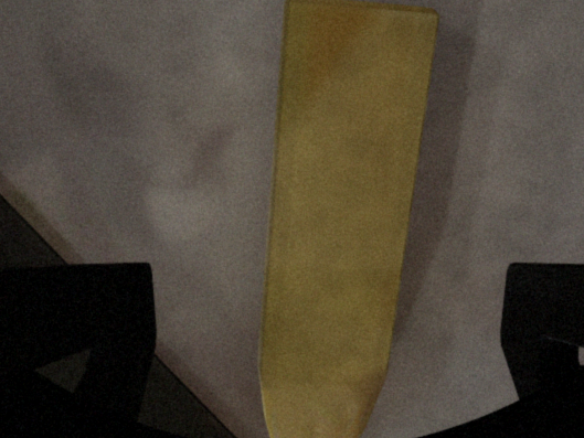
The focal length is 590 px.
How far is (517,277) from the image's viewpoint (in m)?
0.090

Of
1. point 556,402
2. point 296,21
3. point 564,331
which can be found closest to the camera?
point 556,402

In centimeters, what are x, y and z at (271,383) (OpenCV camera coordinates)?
(-0.4, 3.3, 12.0)

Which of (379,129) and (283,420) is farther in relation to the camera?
(283,420)

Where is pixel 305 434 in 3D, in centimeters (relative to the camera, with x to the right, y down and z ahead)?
(0.3, 4.6, 12.8)

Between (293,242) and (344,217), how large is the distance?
0.035 ft

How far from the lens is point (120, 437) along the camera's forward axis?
0.017 metres

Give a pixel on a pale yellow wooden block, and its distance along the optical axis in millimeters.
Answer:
(337, 49), 98 millimeters

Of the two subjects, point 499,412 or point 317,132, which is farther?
point 317,132

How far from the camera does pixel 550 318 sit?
0.078 m

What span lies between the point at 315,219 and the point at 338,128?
0.017m

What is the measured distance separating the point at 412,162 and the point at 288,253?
2.8 centimetres

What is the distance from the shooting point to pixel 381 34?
0.098 meters

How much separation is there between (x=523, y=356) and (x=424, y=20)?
56 mm

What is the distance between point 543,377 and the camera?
0.081 m

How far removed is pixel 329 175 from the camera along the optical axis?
105 mm

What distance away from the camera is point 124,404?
0.082 m

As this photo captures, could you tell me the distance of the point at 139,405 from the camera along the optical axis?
0.089m
